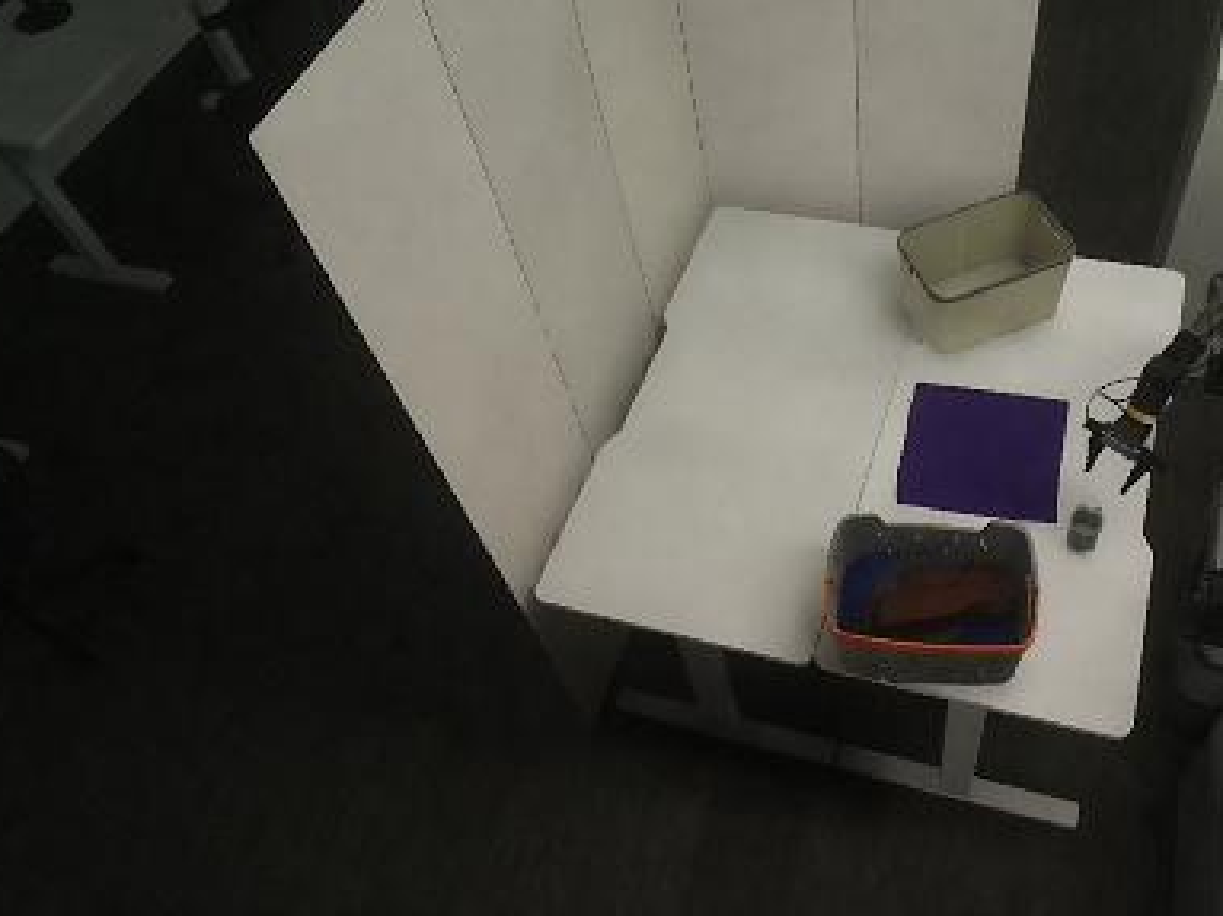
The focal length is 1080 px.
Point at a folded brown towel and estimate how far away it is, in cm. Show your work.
Position in the image: (956, 601)
Edges: (872, 611), (1015, 589)
Apparent span = √((1015 - 872)² + (611 - 589)²) = 145 px
Real span ≈ 27.6 cm
Depth = focal length · real span / apparent span = 1080 · 27.6 / 145 = 205.6 cm
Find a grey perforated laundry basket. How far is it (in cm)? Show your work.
Position in the image: (949, 659)
Edges: (824, 595), (1038, 606)
Apparent span = √((1038 - 824)² + (606 - 595)²) = 214 px
Real span ≈ 38.3 cm
Depth = focal length · real span / apparent span = 1080 · 38.3 / 214 = 193.3 cm
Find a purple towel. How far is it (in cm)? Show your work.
Position in the image: (981, 464)
Edges: (903, 444), (1062, 462)
Apparent span = √((1062 - 903)² + (462 - 444)²) = 160 px
Real span ≈ 33.7 cm
Depth = focal length · real span / apparent span = 1080 · 33.7 / 160 = 227.5 cm
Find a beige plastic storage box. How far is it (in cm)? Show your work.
Position in the image: (994, 247)
Edges: (904, 299), (1072, 239)
Apparent span = √((1072 - 904)² + (299 - 239)²) = 178 px
Real span ≈ 39.3 cm
Depth = focal length · real span / apparent span = 1080 · 39.3 / 178 = 238.4 cm
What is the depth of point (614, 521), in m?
2.319
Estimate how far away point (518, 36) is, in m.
1.841
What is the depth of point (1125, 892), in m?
2.498
